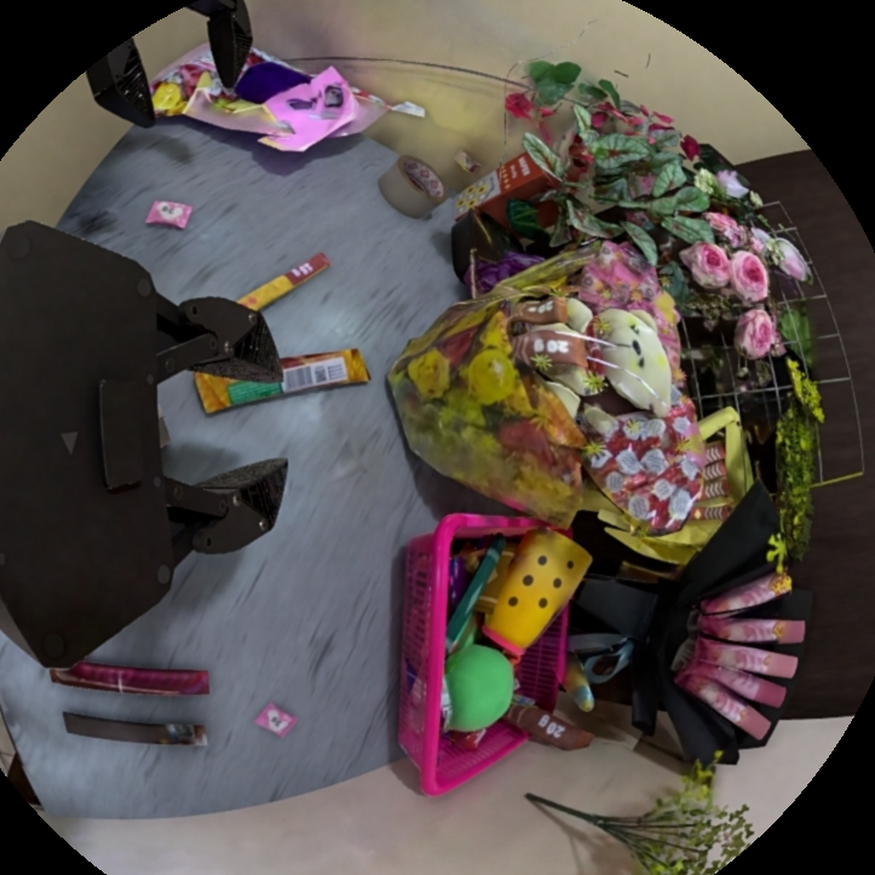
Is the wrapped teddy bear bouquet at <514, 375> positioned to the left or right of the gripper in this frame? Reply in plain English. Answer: Looks like right.
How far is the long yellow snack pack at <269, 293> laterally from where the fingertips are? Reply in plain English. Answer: 56 millimetres left, roughly.
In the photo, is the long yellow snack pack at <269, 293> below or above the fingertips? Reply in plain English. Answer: In the photo, the long yellow snack pack at <269, 293> is above the fingertips.
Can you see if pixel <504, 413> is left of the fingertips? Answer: No
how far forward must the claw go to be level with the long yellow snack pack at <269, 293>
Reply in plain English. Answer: 90 millimetres or so.
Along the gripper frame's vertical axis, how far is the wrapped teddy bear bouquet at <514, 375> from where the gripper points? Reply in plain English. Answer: Looks like 33 millimetres up.
